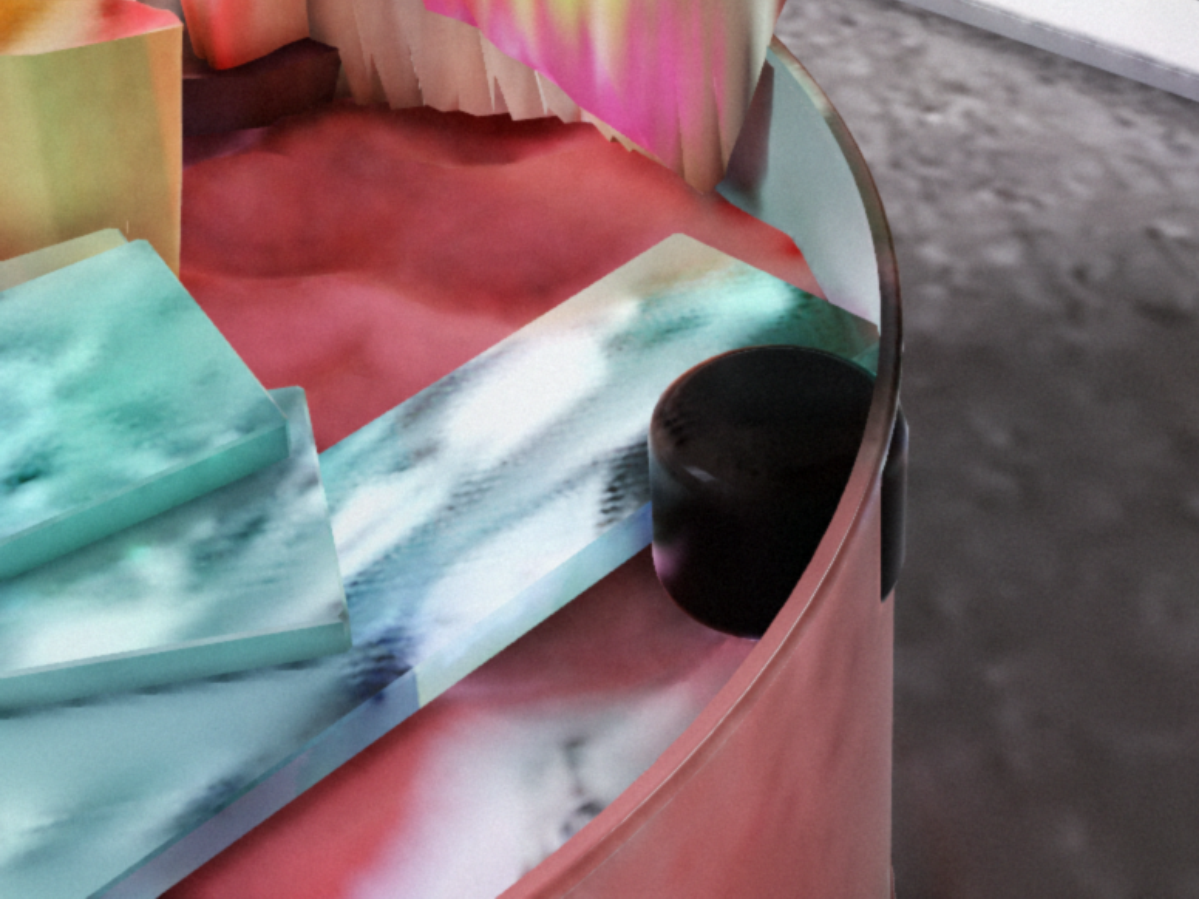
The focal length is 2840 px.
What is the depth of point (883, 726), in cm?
27.8
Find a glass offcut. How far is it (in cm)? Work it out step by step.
Pixel: (141, 586)
Edges: (34, 567), (329, 517)
Size in pixels = √((329 − 34)² + (567 − 517)²) = 299 px
True size ≈ 2.6 cm
Distance from the camera = focal length × true size / size in pixels = 2840 × 2.6 / 299 = 24.7 cm
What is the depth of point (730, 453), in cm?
25.5
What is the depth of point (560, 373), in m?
0.28
